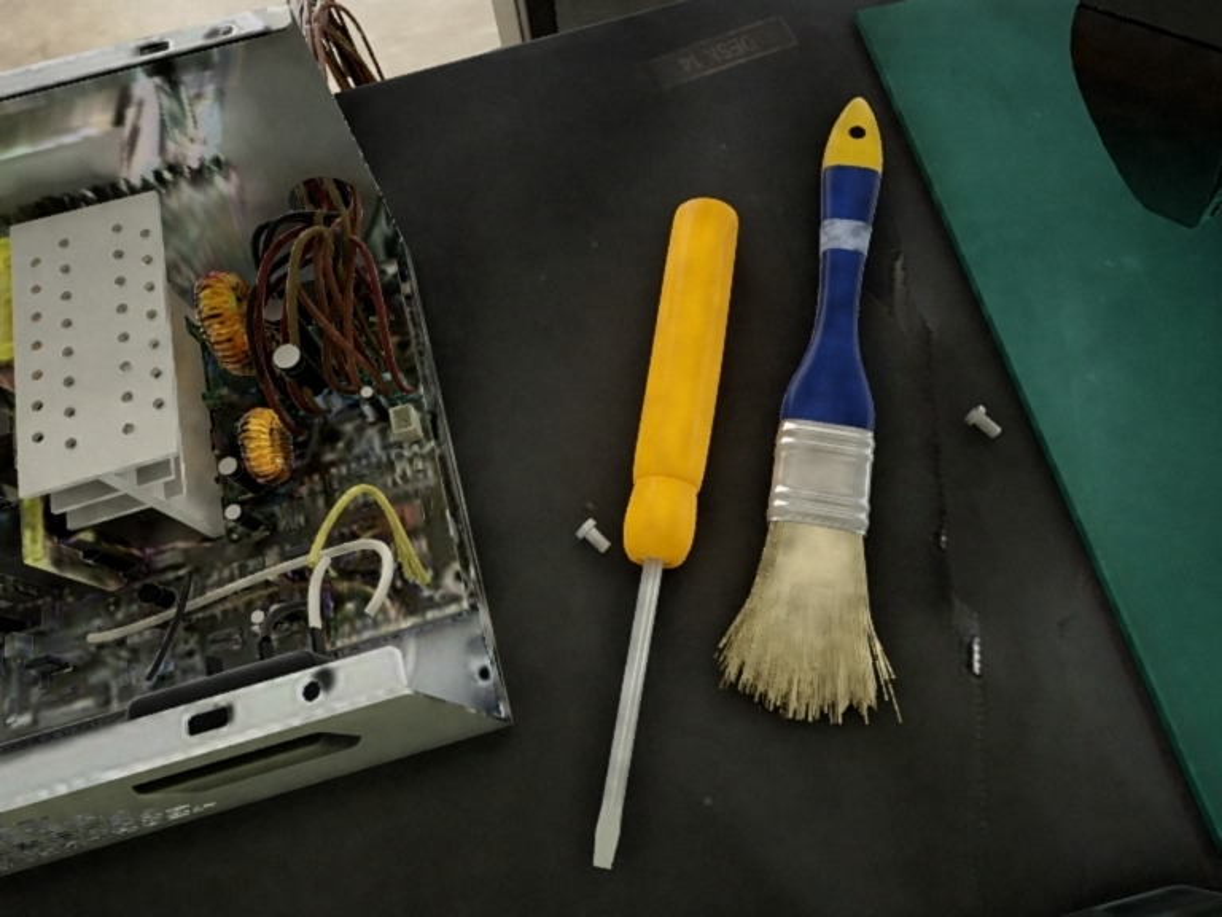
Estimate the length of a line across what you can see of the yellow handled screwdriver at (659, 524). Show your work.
Physical span ≈ 16.8 cm
Edges: (604, 867), (712, 199)
Apparent span = √((712 - 604)² + (867 - 199)²) = 677 px
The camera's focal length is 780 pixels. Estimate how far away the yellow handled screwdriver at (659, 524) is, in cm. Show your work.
Distance from the camera = focal length × physical span / apparent span = 780 × 16.8 / 677 = 19.4 cm
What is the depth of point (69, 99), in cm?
16.3
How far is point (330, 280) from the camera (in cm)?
19.3
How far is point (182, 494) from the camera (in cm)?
17.4
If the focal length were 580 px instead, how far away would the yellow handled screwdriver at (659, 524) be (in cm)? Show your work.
Distance from the camera = focal length × physical span / apparent span = 580 × 16.8 / 677 = 14.4 cm
